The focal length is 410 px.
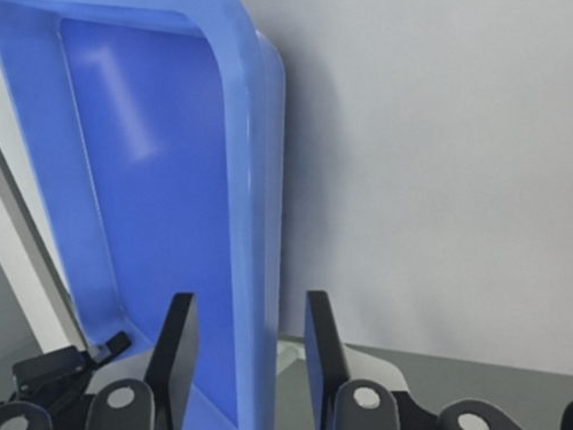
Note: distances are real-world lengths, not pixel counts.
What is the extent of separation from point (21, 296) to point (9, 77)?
1.01 meters

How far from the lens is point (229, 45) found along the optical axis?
5.18 inches

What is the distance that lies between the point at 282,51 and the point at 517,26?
0.296 ft

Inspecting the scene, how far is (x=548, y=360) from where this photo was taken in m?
0.15

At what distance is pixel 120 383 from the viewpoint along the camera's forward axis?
0.08 meters

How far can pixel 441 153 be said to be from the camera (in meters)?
0.15

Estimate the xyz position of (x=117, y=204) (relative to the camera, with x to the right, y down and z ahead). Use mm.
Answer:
(-153, -9, 357)

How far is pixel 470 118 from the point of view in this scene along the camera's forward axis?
0.14 meters

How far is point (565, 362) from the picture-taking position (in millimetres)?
143

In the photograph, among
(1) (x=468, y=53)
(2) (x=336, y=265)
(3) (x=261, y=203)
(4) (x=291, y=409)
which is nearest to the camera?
(1) (x=468, y=53)

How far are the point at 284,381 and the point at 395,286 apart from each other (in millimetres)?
1741

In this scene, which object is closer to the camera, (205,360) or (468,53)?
(468,53)

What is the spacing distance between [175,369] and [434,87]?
0.12 m

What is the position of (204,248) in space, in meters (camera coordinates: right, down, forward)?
(-0.057, 0.023, 0.277)

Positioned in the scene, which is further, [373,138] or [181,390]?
[373,138]

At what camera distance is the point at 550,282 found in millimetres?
137

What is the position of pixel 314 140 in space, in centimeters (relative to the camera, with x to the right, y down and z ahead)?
(1.2, -3.3, 18.2)

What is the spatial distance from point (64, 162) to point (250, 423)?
27.9cm

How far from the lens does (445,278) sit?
0.16 metres

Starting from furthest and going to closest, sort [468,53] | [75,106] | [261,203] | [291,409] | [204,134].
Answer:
[291,409], [75,106], [204,134], [261,203], [468,53]

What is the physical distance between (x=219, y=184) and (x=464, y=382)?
3.713 feet

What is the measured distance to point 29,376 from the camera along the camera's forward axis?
1.182ft

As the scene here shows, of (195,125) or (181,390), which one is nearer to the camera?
(181,390)
